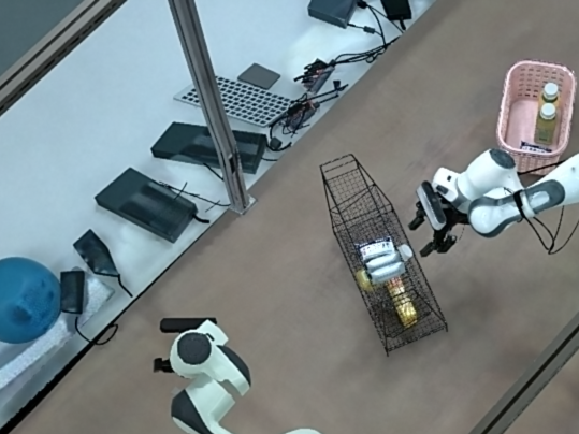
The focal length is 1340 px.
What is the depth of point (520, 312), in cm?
367.0
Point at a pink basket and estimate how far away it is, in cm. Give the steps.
Position in the image: (514, 132)
Opposite edges: (500, 111), (570, 122)
Size in the image = √((570 − 500)² + (122 − 111)²) = 71 px
Actual size ≈ 19.2 cm
Depth = focal length × actual size / size in the image = 1340 × 19.2 / 71 = 362.4 cm
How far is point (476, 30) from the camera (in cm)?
396.5
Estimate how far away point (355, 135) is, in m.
3.86
